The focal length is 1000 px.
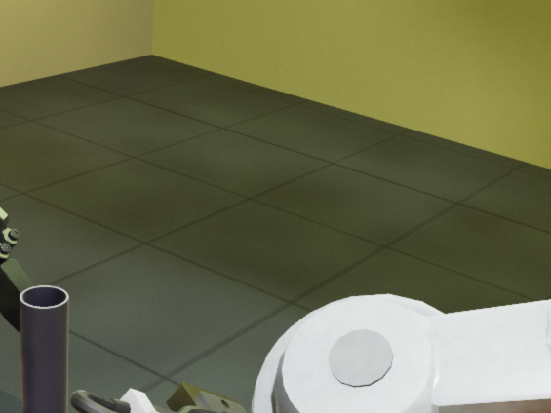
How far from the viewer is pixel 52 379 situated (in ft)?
1.66

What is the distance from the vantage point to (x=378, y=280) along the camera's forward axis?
247.3 centimetres

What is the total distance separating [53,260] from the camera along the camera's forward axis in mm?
2400

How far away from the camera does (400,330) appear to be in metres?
0.34

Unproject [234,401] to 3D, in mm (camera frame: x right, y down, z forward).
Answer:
(-18, 86, 438)

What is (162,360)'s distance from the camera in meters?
2.02

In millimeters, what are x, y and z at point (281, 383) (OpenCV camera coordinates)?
(2, 61, 341)

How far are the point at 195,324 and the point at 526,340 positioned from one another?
1877 millimetres

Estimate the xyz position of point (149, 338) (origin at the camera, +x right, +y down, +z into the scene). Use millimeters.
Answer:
(-266, 279, 2103)

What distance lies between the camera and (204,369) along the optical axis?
2009mm

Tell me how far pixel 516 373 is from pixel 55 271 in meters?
2.12

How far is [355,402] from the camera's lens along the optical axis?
326 mm

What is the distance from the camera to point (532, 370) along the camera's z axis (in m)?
0.32

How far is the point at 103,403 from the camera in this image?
36.1 cm

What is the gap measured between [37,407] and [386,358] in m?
0.24
